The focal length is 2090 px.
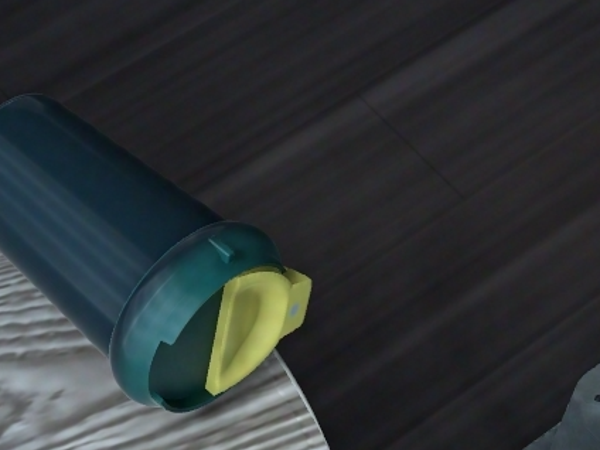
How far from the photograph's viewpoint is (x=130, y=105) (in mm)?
2312

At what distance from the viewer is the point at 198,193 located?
2.254m

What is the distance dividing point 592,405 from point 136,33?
0.855 metres

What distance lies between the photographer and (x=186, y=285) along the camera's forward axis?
2.664 ft

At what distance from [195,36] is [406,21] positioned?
24.7cm

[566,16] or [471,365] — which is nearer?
[471,365]

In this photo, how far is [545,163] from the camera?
2.327 m

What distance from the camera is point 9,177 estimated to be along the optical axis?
2.823 ft

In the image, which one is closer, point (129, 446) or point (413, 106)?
point (129, 446)

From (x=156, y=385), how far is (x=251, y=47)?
156.5cm

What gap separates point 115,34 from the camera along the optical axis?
2367 millimetres

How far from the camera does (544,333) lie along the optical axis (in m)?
2.198

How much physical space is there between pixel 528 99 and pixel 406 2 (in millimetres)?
191

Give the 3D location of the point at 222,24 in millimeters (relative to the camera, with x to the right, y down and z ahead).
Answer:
(-88, -229, 2393)

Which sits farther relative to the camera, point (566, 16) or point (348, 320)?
point (566, 16)

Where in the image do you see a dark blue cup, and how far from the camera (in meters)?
(217,304), 0.834 meters

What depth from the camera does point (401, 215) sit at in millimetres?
2265

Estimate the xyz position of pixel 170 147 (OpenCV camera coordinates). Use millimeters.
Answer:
(-142, -84, 2284)
